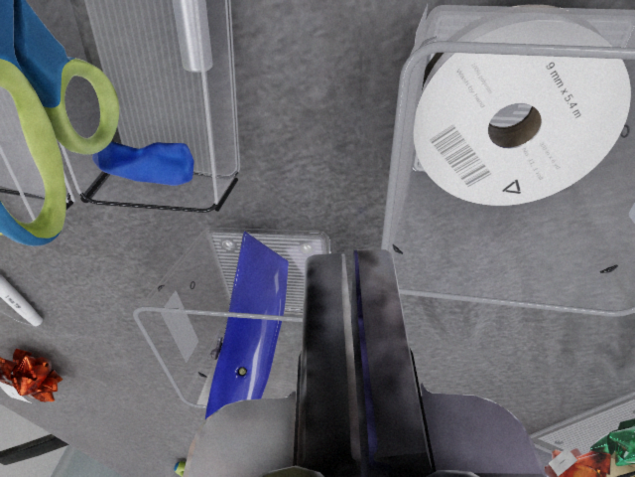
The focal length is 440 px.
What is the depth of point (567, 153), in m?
0.189
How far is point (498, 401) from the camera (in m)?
0.370
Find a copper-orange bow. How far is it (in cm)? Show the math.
Location: (28, 370)
Edges: (22, 400), (34, 357)
Size in the image = √((34 − 22)² + (400 − 357)²) = 45 px
Physical size ≈ 4.1 cm
Depth = focal length × physical size ÷ size in the image = 440 × 4.1 ÷ 45 = 40.1 cm
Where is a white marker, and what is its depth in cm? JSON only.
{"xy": [5, 285], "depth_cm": 35.6}
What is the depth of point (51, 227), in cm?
19.8
